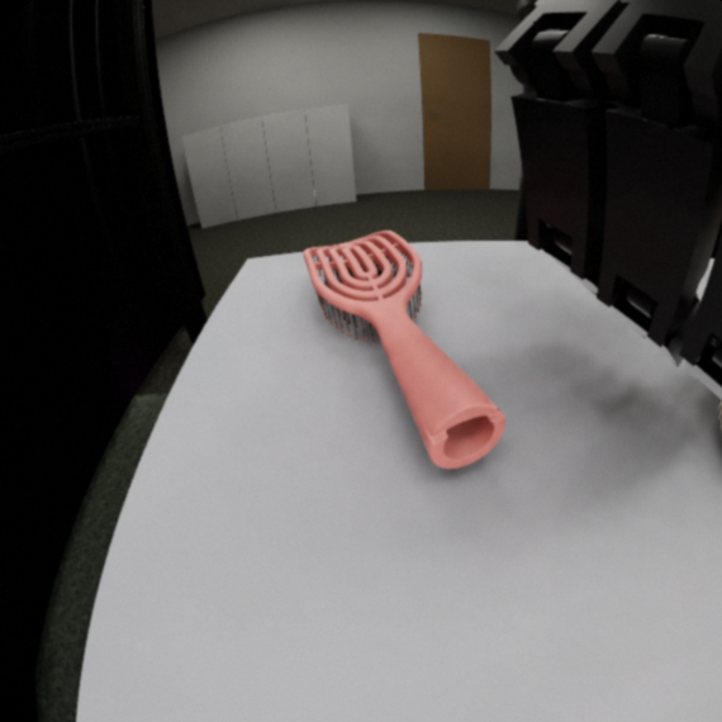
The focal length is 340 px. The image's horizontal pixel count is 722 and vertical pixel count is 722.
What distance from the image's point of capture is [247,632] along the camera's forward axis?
0.290 feet

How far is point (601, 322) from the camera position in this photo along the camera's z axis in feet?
0.69

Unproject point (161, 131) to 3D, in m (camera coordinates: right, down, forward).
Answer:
(-0.993, -1.122, 1.231)

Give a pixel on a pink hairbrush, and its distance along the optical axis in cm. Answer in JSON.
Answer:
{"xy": [428, 383], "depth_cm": 12.8}

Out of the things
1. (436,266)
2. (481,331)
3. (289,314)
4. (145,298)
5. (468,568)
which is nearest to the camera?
(468,568)

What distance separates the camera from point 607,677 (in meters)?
0.06

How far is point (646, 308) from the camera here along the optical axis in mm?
78

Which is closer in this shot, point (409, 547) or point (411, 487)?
point (409, 547)

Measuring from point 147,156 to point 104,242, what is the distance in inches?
13.87

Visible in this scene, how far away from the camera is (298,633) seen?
0.290 ft

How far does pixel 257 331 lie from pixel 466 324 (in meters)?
0.14

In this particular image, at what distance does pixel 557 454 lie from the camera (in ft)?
0.44

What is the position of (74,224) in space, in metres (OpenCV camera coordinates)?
(-0.985, -0.461, 0.826)

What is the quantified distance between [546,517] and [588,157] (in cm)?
12.5

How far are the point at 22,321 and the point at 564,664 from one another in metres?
1.19

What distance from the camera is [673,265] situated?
5.8 cm

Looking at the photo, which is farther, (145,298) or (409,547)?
(145,298)

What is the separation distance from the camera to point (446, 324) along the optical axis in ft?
0.73
